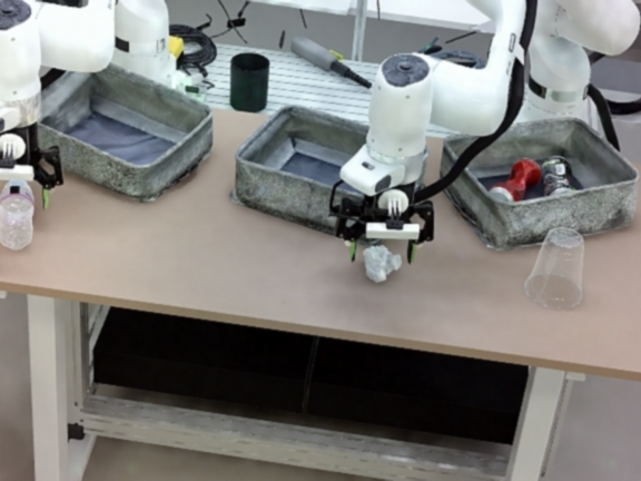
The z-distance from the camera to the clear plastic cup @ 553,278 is 2.17 m.
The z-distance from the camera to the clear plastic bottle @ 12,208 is 2.19 m.
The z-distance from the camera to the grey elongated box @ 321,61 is 3.04 m.
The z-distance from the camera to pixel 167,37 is 2.73 m.
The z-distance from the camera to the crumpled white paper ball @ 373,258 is 2.20 m.
